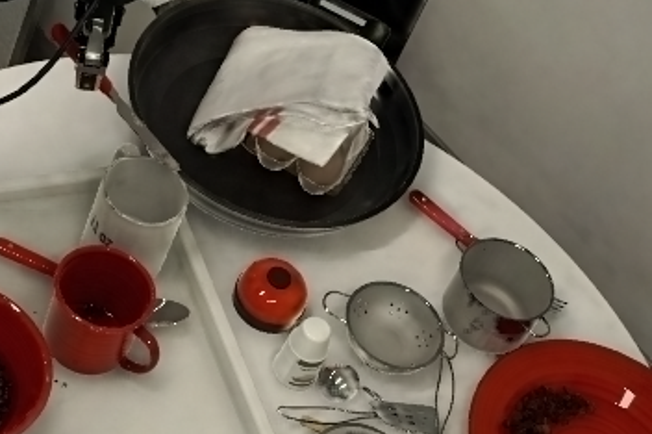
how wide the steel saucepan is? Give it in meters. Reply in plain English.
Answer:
Best guess: 0.10 m.
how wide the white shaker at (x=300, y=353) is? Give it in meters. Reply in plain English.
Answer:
Best guess: 0.04 m.
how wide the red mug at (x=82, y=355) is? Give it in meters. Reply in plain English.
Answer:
Best guess: 0.09 m.
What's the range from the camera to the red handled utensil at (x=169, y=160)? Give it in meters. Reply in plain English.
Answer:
1.63 m or so.
